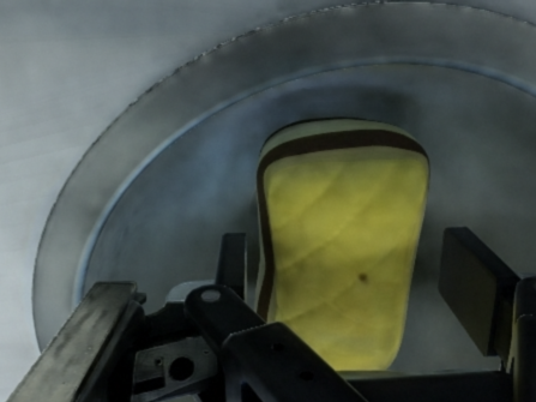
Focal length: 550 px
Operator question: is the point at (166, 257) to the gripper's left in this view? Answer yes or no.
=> Yes
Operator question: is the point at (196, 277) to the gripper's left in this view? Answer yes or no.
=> Yes
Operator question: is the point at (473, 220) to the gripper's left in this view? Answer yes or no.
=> No
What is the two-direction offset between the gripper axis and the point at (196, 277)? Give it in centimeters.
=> Left by 4.7 centimeters, down by 1.8 centimeters
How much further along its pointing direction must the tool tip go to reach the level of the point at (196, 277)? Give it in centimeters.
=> 1.8 centimeters
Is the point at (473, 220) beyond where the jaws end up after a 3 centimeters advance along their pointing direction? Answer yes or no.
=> No
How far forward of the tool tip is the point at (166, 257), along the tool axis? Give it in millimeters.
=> 9 millimeters
